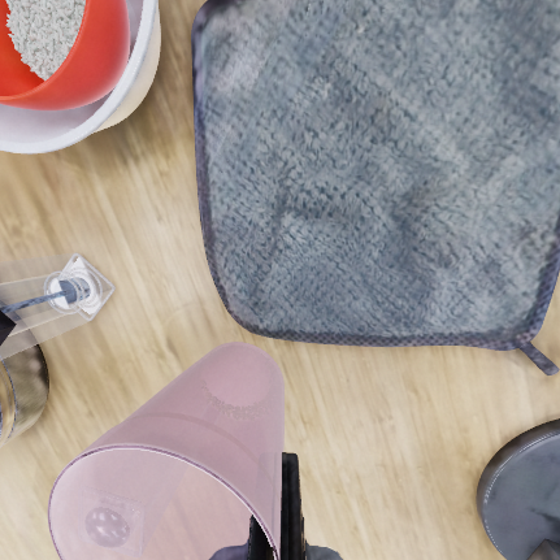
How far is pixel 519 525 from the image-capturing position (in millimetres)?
182

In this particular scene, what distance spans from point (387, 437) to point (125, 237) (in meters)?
0.254

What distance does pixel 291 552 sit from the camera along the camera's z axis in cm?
6.9

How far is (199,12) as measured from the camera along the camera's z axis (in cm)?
13.6

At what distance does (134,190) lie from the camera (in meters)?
0.174

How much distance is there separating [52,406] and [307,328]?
25.2 cm

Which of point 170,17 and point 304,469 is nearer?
point 170,17

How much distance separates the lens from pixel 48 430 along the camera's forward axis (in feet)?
0.810

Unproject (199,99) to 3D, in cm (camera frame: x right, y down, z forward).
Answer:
(-4.9, -11.5, 14.6)

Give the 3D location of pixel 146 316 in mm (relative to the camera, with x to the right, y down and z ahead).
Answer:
(-106, 26, 199)

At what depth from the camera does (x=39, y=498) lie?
27.3 centimetres

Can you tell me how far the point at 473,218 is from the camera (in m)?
0.133

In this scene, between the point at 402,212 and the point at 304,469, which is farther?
the point at 304,469

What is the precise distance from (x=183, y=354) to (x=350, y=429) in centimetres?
14.6

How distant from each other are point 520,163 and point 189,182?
19.8 centimetres

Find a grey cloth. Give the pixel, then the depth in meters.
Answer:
(464, 152), 0.125 meters

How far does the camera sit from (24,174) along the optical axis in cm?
18.5

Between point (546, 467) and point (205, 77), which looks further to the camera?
point (546, 467)
